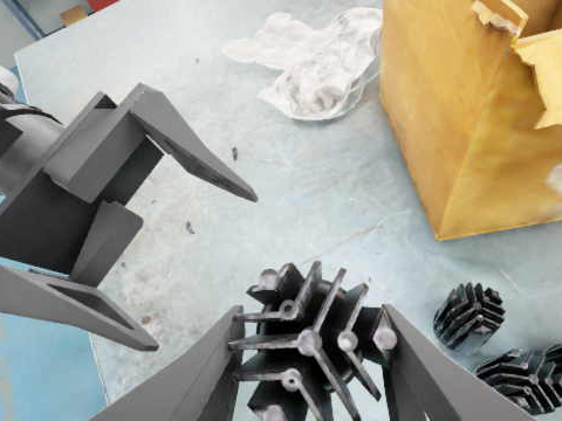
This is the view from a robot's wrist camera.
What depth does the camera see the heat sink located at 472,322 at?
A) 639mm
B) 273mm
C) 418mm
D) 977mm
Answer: B
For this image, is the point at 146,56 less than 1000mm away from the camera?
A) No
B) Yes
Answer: B
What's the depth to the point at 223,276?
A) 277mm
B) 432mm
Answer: B
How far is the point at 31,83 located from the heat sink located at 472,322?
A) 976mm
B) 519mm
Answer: A
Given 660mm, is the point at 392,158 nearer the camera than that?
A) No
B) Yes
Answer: B
